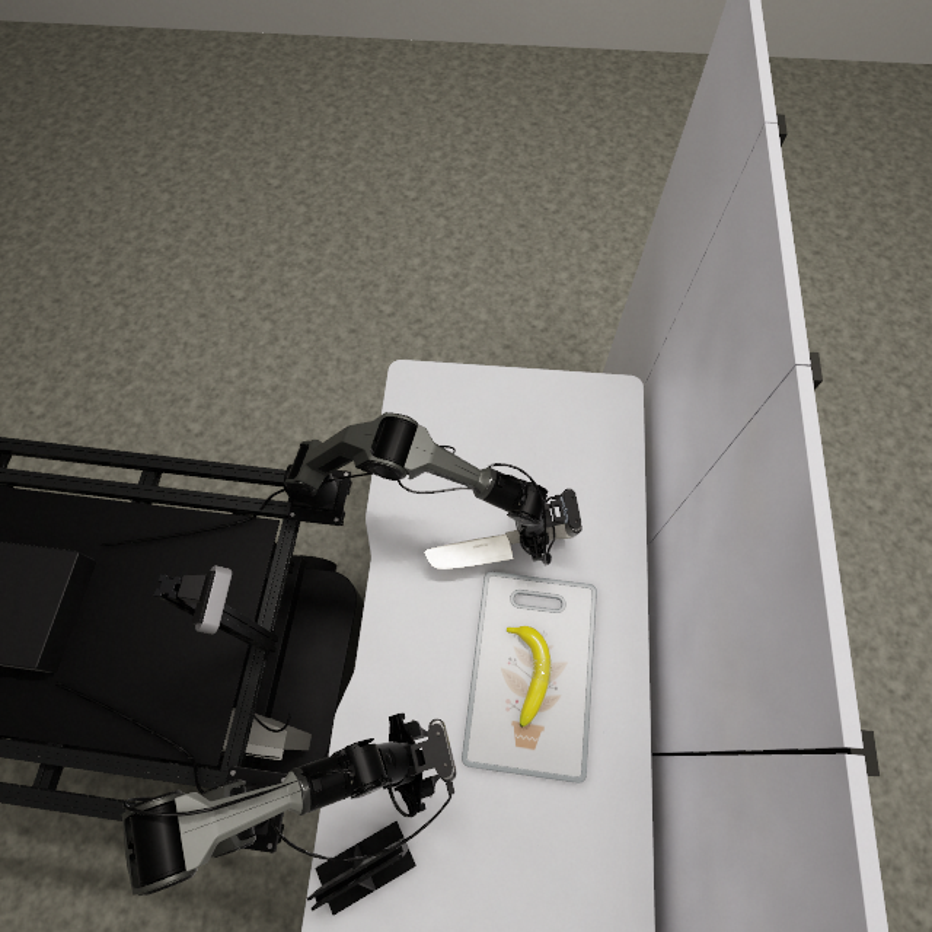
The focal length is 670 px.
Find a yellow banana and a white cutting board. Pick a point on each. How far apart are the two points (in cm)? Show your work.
Yellow banana: at (538, 682), depth ≈ 124.9 cm
White cutting board: at (492, 708), depth ≈ 126.8 cm
Difference in the image plane ≈ 10.0 cm
Depth difference = 126.8 − 124.9 = 1.9 cm
Straight-line distance = √(difference in the image plane² + depth difference²) = √(10.0² + 1.9²) = 10.2 cm
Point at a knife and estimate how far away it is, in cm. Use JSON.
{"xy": [474, 546], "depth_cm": 134.2}
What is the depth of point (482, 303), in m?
2.562
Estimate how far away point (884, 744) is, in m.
1.929
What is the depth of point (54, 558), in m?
1.342
